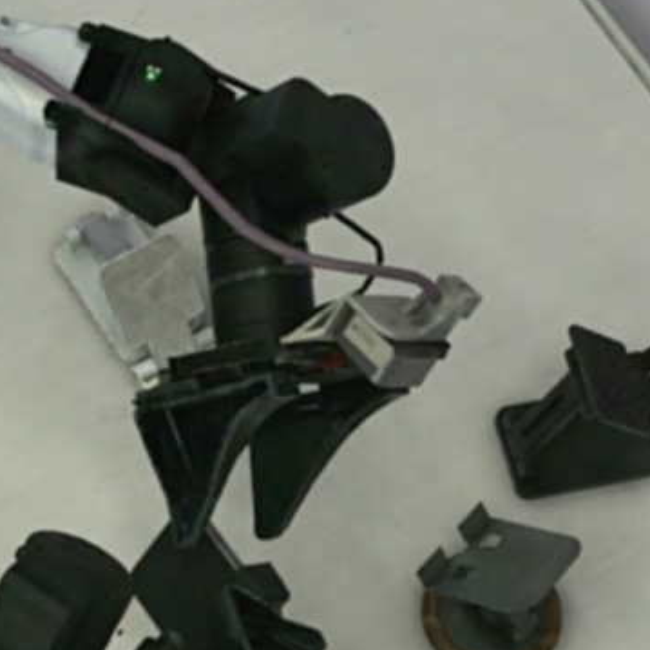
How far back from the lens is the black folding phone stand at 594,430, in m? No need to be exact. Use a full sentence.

Relative to the camera, the black folding phone stand at 594,430 sits at a depth of 1.32m.

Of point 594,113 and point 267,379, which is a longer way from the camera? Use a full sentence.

Of the two, point 594,113 and point 267,379, the farther is point 594,113.

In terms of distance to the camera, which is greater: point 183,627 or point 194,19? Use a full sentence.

Seen from the camera, of point 183,627 and point 194,19 the further one is point 194,19.

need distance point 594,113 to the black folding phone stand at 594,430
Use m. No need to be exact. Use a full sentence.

A string stretched from point 594,113 to the black folding phone stand at 594,430 would measure 0.28m.

